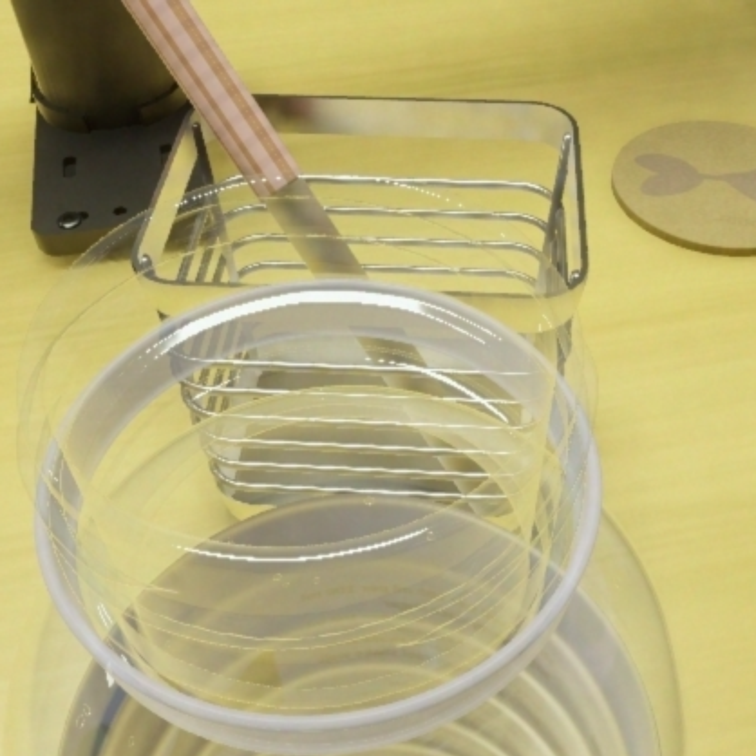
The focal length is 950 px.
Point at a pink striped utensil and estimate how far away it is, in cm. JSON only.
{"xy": [203, 64], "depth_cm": 24.4}
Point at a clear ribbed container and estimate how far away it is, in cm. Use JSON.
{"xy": [268, 695], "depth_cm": 6.0}
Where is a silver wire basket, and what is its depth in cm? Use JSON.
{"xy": [415, 116], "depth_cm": 26.2}
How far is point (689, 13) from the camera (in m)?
0.498
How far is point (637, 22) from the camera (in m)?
0.492
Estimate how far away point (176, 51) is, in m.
0.243
